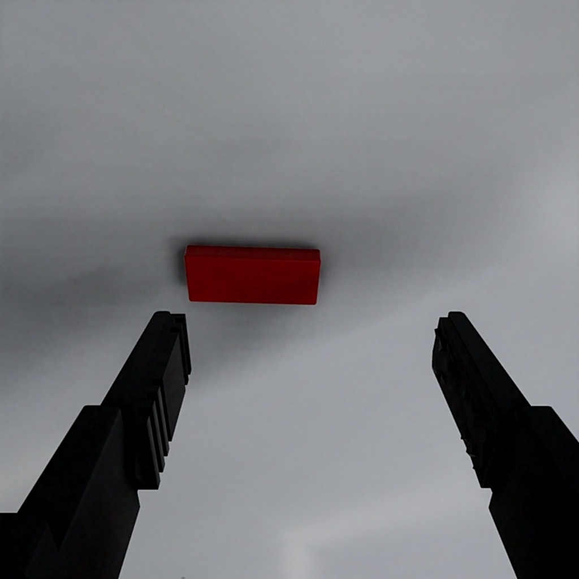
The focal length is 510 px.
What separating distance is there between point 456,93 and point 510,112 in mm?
16

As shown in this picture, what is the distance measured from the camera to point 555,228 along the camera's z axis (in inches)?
6.29

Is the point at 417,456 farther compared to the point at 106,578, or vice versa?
the point at 417,456

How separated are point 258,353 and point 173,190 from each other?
0.250 feet

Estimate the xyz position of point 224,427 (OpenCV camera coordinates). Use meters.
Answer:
(-0.030, 0.064, 0.233)

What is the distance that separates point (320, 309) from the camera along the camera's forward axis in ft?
0.599

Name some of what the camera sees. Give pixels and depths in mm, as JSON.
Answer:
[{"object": "red domino", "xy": [256, 281], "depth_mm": 164}]

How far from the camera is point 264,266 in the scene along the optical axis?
160 mm

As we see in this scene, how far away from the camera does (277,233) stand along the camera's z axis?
0.526 feet

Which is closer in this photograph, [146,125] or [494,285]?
[146,125]

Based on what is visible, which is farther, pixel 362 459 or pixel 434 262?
pixel 362 459

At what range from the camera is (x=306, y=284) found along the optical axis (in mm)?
165

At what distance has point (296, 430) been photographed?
9.23 inches

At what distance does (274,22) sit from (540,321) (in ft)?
0.458

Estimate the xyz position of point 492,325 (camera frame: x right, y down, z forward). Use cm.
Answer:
(7.6, 1.3, 18.9)

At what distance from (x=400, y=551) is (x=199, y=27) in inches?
12.79

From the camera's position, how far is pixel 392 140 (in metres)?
0.140

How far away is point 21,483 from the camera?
0.875ft
